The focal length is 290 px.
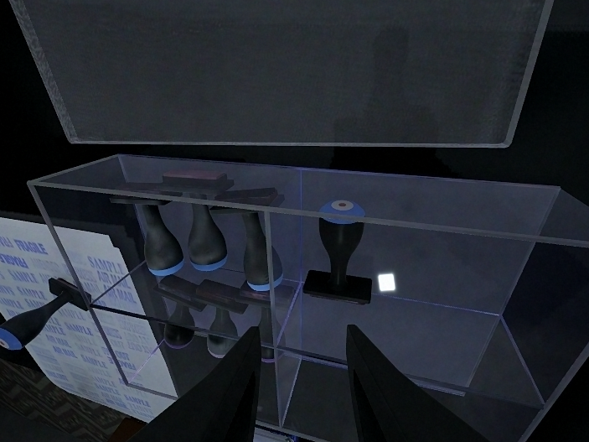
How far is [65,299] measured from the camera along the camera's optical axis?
0.823 feet

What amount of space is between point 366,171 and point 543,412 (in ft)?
0.414

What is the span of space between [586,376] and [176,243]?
262 millimetres

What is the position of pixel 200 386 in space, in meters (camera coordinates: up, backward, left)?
(-0.039, -0.067, 0.022)

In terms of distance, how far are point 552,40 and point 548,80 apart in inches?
0.54

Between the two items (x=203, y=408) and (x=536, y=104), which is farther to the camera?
(x=536, y=104)

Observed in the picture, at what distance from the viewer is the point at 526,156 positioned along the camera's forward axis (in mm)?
125

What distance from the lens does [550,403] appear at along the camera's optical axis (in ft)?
0.368

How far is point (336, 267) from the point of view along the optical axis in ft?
0.513

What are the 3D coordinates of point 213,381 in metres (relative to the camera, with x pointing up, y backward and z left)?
(-0.039, -0.069, 0.020)

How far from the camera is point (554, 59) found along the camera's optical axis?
0.357 feet

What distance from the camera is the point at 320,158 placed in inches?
5.91

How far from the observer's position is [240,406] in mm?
88

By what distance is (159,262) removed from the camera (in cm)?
18.3

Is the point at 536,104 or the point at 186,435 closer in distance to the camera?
the point at 186,435

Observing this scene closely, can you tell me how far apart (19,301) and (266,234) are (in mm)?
346
